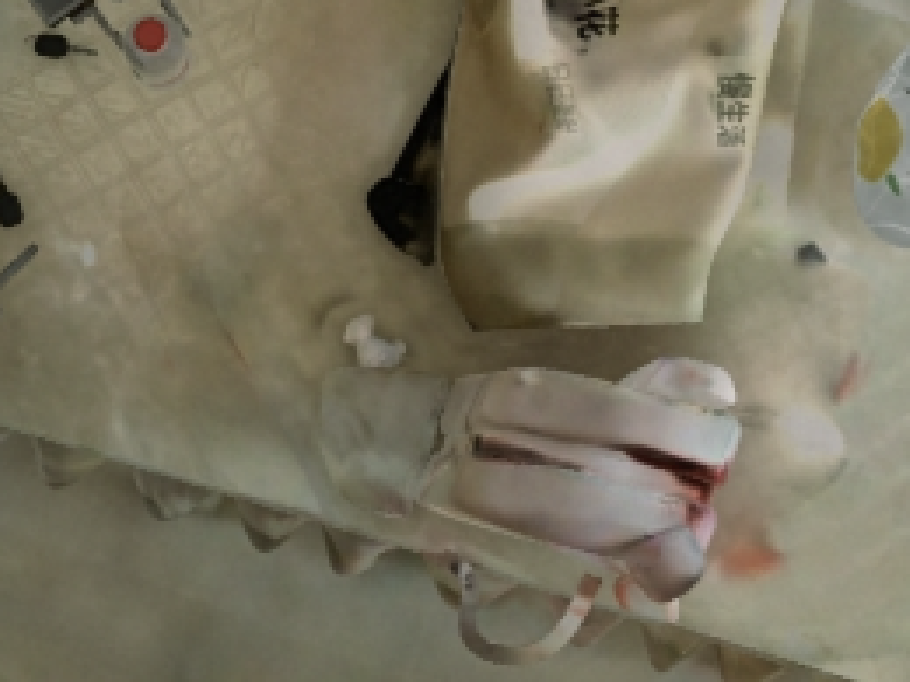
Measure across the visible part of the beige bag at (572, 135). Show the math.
True size ≈ 32.2 cm
Opposite edges: (441, 123), (755, 152)
Apparent size = √((755 - 441)² + (152 - 123)²) = 315 px
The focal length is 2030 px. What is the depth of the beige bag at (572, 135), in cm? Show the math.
Distance from the camera = focal length × true size / apparent size = 2030 × 32.2 / 315 = 207.5 cm
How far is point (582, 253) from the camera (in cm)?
200.3
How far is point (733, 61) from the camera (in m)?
2.094
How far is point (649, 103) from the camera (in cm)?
207.7
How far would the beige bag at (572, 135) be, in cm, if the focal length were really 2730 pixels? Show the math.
Distance from the camera = focal length × true size / apparent size = 2730 × 32.2 / 315 = 279.1 cm
